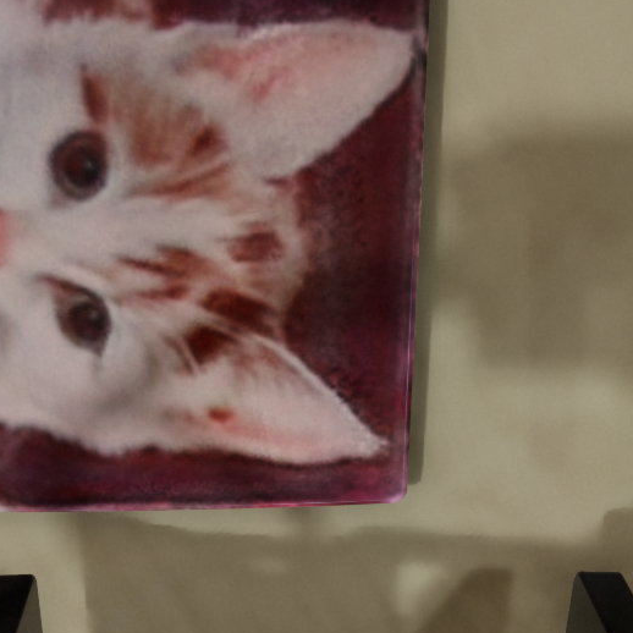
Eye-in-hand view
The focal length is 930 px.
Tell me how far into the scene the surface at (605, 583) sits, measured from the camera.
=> 14.7 centimeters.
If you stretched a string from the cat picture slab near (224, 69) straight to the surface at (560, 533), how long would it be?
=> 10.4 centimeters.
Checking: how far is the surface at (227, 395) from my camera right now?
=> 14.8 centimeters.
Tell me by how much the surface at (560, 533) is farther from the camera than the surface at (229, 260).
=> 3.4 centimeters.
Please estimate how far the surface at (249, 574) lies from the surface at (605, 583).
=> 6.3 centimeters.
